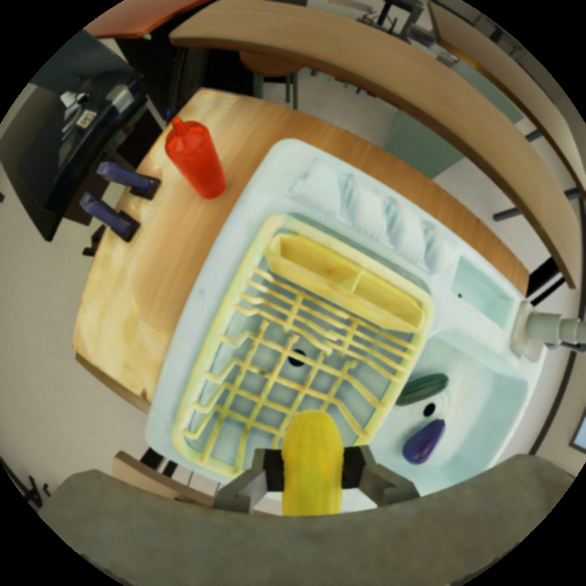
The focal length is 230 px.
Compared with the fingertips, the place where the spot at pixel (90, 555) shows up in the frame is lower.
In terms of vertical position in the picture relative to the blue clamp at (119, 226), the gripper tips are further down.
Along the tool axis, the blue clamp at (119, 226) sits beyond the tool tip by 9.7 centimeters.
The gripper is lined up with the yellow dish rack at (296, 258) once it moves 0.8 centimeters to the left and 10.4 centimeters up.
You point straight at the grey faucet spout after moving 22.5 centimeters to the right and 4.9 centimeters up.
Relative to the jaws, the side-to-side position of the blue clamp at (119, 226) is 18.8 centimeters to the left.
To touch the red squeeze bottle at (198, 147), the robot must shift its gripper 7.5 centimeters to the left, 18.2 centimeters up and 4.2 centimeters forward.
